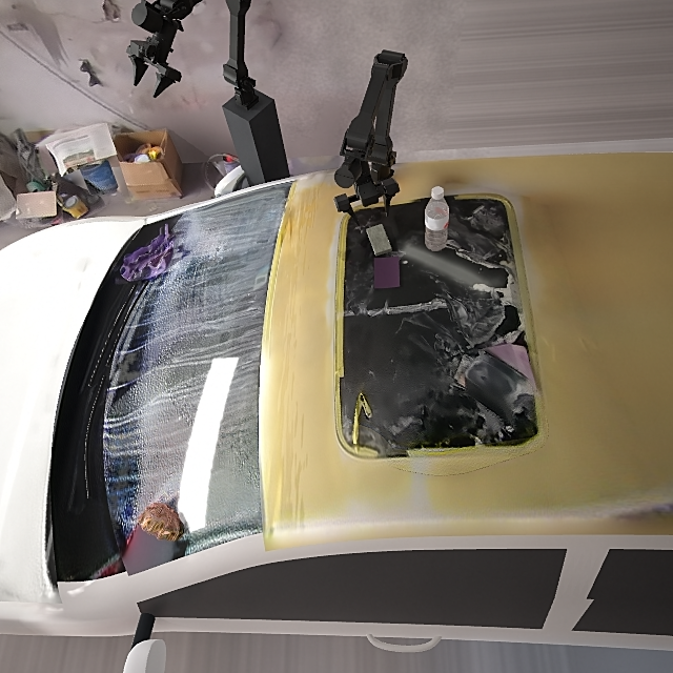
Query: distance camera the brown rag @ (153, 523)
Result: 1.52 m
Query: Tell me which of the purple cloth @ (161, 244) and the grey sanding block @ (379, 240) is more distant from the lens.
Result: the purple cloth
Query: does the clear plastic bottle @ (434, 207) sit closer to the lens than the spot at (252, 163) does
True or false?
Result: true
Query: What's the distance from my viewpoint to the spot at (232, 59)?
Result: 1.80 m
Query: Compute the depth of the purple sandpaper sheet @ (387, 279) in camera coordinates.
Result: 1.56 m
